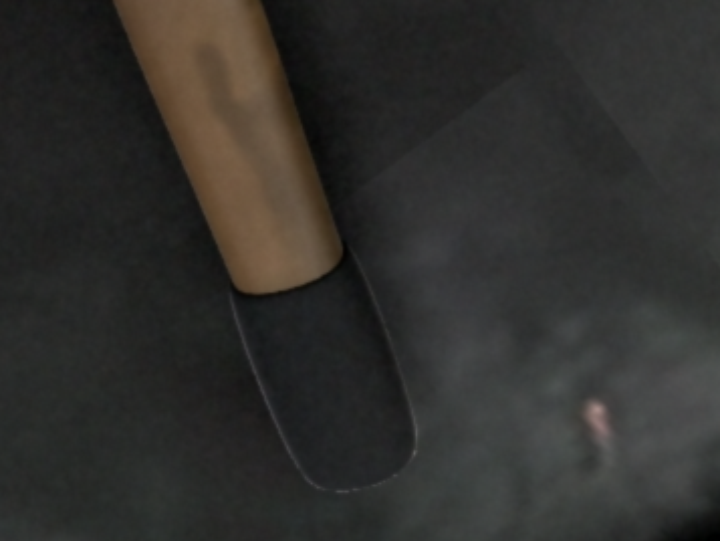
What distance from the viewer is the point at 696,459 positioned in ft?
0.84

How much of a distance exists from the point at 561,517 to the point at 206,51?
0.17 metres

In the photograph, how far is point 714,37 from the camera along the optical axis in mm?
197

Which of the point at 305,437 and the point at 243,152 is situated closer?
the point at 243,152

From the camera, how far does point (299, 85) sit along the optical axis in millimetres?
201

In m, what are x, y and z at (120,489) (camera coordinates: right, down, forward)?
(-0.069, 0.064, 0.256)

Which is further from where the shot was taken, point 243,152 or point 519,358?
point 519,358

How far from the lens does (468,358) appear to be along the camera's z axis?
0.24m

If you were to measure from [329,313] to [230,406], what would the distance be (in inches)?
2.30

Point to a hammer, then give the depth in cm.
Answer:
[303, 265], 19.6 cm

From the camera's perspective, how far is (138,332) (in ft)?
0.76

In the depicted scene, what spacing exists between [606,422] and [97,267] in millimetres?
144

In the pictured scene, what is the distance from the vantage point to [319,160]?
0.686 feet

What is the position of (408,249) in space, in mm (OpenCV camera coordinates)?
(12, -5, 221)

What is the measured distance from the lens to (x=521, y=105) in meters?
0.20

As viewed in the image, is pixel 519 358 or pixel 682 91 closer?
pixel 682 91

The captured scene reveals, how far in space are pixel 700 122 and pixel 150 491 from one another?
17.9cm

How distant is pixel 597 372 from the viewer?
0.788 ft
